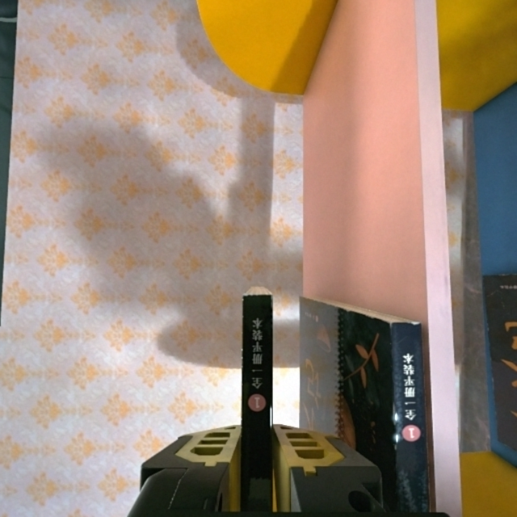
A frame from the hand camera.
[request] how far ahead along the gripper direction is point [221, 249]
[a] 32.7 centimetres
[b] 47.0 centimetres
[c] 15.9 centimetres
[d] 22.8 centimetres
[reply] a
[request] offset fingertips→point [254, 202], gripper frame, all three axes
[a] left 0.7 centimetres, down 24.6 centimetres, forward 32.5 centimetres
[b] left 0.7 centimetres, up 24.6 centimetres, forward 32.5 centimetres
[reply] b
[request] Is it a move to the right to line the TCP up with point [300, 326]?
[a] Yes
[b] No
[reply] a
[request] Do you need to move left to be aligned with point [221, 249]?
[a] Yes
[b] No
[reply] a
[request] If the hand keeps moving straight where it points, how far until the fingertips are level with point [300, 326]?
[a] 12.0 centimetres
[b] 25.4 centimetres
[reply] a
